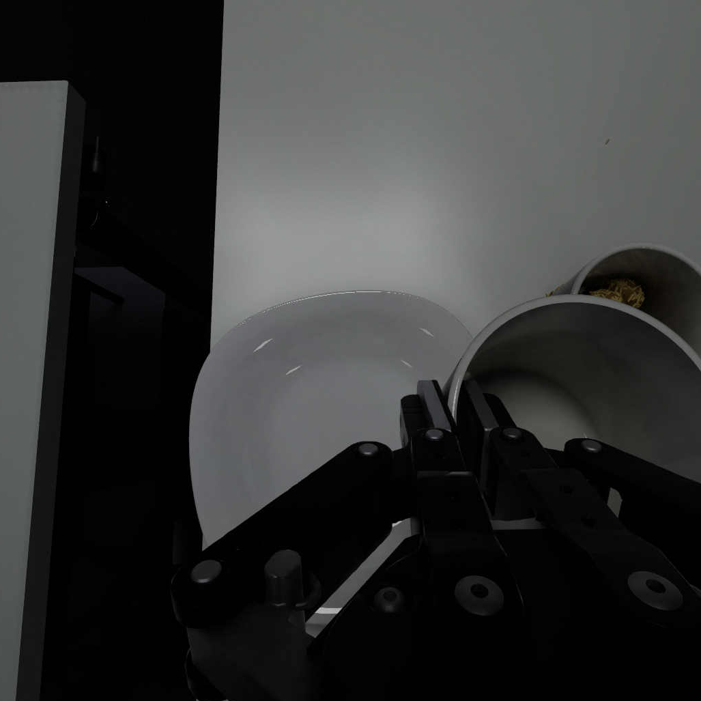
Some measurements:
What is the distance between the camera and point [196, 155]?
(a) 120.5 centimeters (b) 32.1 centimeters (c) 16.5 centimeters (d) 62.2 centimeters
(a)
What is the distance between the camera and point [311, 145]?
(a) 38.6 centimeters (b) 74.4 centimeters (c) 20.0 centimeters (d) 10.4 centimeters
(a)
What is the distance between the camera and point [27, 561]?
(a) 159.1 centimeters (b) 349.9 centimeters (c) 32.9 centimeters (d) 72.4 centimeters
(c)
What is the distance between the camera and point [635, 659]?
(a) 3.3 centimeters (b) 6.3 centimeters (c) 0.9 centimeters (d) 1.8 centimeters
(b)
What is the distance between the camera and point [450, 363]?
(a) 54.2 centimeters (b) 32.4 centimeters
(b)
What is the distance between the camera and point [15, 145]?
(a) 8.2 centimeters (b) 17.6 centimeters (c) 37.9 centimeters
(c)
